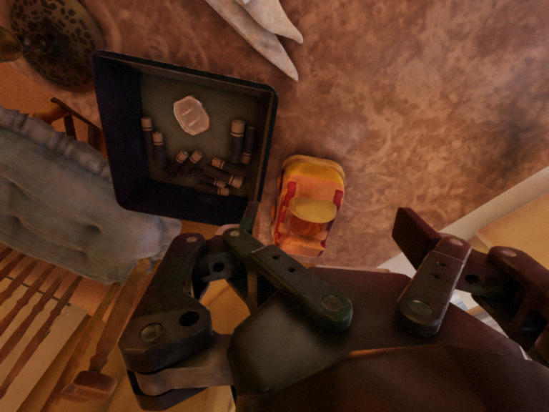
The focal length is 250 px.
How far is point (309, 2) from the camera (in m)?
0.236
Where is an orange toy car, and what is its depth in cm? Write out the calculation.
Location: (297, 199)
Endpoints: (297, 255), (316, 158)
Span in pixels = √((316 − 297)² + (255 − 158)²) = 99 px
Real span ≈ 12.4 cm
Depth = focal length × real span / span in pixels = 250 × 12.4 / 99 = 31.3 cm
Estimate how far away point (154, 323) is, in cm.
7.1
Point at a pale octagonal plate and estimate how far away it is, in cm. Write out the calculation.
Location: (191, 114)
Endpoints: (178, 122), (205, 108)
Span in pixels = √((205 − 178)² + (122 − 108)²) = 30 px
Real span ≈ 3.6 cm
Depth = focal length × real span / span in pixels = 250 × 3.6 / 30 = 30.0 cm
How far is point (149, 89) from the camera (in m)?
0.280
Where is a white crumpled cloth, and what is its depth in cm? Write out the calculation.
Location: (249, 18)
Endpoints: (248, 43), (282, 8)
Span in pixels = √((282 − 248)² + (43 − 8)²) = 49 px
Real span ≈ 4.1 cm
Depth = focal length × real span / span in pixels = 250 × 4.1 / 49 = 20.9 cm
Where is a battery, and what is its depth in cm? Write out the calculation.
Location: (182, 168)
Endpoints: (177, 175), (201, 151)
Span in pixels = √((201 − 177)² + (175 − 151)²) = 34 px
Real span ≈ 4.5 cm
Depth = focal length × real span / span in pixels = 250 × 4.5 / 34 = 33.1 cm
